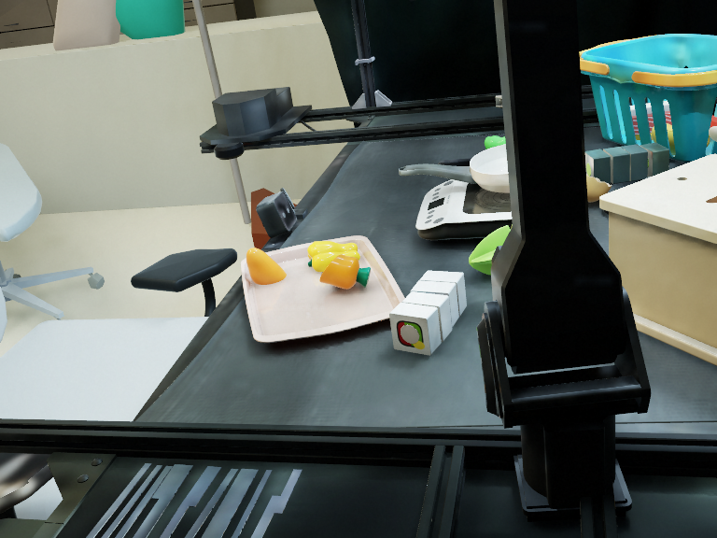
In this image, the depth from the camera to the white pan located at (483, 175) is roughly 35.9 inches.
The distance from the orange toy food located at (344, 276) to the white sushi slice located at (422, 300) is 4.9 inches.
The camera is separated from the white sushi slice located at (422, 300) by 27.5 inches.
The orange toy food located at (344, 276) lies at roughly 31.6 inches from the camera.
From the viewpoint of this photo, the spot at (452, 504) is 19.0 inches away.
